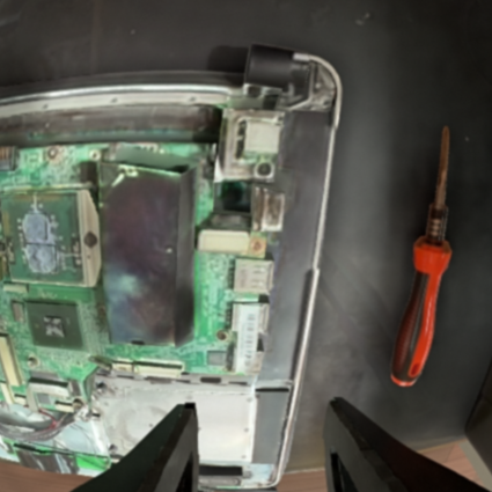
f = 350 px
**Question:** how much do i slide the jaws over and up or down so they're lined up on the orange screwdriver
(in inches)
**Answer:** right 3.2; up 1.0

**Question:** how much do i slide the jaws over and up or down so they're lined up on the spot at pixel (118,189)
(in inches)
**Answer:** left 1.8; up 2.3

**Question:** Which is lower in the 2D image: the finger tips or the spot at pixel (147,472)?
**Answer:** the spot at pixel (147,472)

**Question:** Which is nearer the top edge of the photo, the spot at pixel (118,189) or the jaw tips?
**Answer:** the spot at pixel (118,189)

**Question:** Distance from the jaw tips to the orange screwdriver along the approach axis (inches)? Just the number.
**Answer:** 2.5

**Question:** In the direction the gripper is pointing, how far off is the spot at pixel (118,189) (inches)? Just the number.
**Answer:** 1.7

